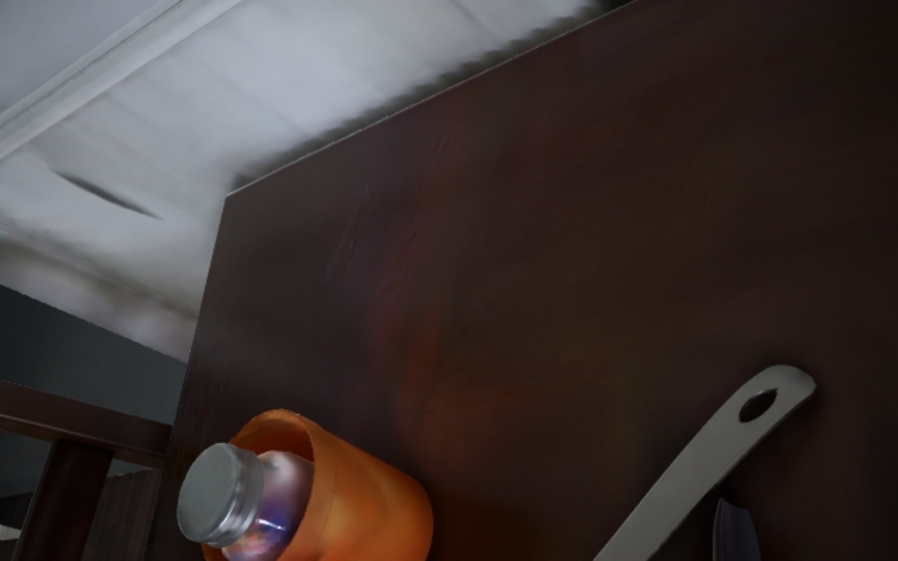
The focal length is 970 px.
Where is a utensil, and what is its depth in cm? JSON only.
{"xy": [723, 441], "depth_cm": 35.8}
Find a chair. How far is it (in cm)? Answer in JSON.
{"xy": [66, 504], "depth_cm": 65.3}
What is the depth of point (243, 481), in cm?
39.4
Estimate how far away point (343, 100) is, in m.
0.661
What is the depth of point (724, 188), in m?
0.428
